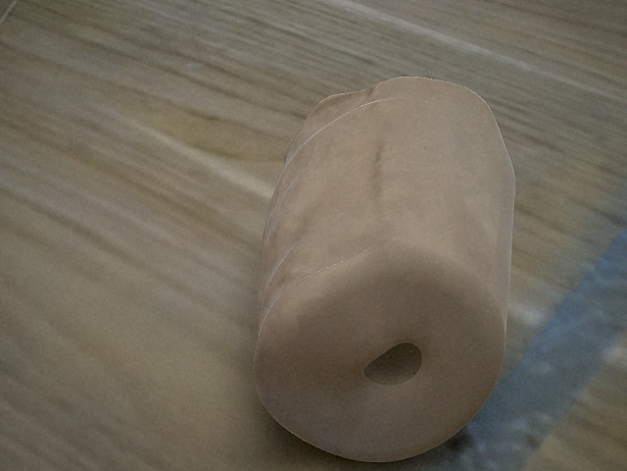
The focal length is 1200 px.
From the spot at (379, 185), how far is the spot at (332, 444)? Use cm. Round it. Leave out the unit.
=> 6
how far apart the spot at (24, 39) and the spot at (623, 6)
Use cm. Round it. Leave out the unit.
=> 22
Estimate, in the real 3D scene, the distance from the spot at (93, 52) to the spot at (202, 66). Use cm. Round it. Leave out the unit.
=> 4
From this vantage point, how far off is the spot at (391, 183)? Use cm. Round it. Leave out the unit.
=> 28
